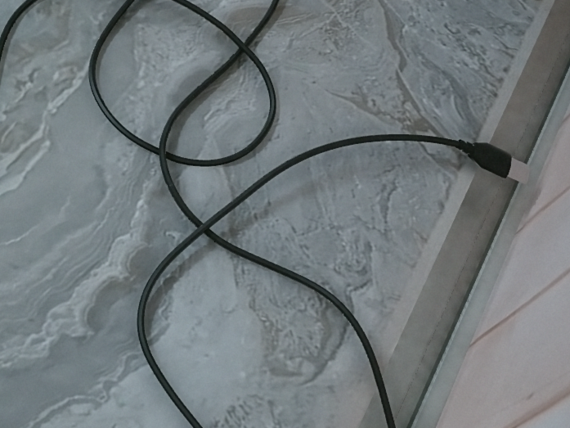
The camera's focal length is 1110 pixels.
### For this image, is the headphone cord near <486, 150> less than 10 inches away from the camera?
no

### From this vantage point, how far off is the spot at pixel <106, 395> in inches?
Looks like 19.0 inches.

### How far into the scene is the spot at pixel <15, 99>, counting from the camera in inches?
Looks like 21.5 inches.

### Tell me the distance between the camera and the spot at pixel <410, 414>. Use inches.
Close to 21.1 inches.

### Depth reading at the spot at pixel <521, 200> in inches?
Close to 23.4 inches.

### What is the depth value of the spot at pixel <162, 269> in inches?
About 20.0 inches from the camera.

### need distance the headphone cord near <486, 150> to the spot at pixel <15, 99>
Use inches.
That's roughly 9.3 inches.

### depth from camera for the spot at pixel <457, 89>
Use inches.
About 23.4 inches from the camera.

